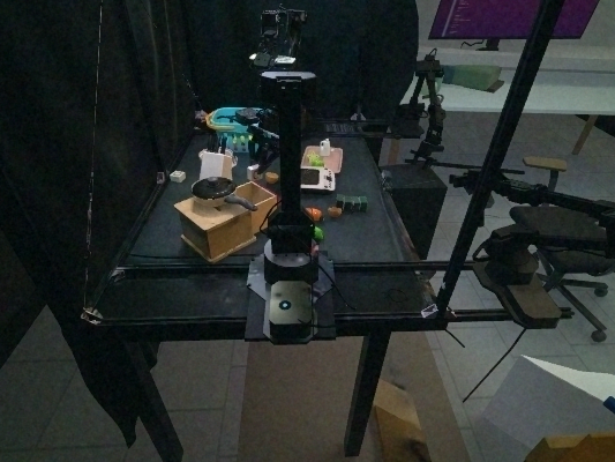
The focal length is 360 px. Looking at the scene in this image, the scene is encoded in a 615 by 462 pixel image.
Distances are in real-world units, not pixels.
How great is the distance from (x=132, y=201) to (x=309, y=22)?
110.8 centimetres

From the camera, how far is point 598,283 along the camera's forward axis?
1.843m

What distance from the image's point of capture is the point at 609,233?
59.2 centimetres

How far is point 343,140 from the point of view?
5.163 ft

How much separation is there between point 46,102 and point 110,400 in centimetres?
72.0

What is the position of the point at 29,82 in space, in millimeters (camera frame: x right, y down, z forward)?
(-473, -253, 631)

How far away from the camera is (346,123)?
173.2 cm

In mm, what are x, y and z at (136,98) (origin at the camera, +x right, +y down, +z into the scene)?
(-509, -395, 1095)

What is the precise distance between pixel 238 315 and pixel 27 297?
1442mm

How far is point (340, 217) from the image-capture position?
1101mm

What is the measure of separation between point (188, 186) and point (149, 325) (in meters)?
0.590

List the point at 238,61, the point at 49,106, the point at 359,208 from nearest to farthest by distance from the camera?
the point at 49,106 → the point at 359,208 → the point at 238,61

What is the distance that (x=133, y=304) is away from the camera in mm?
814

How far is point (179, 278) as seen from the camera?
0.880 metres

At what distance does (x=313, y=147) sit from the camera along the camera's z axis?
4.843 ft

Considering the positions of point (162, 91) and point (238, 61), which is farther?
point (238, 61)

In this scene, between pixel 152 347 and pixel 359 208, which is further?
pixel 152 347

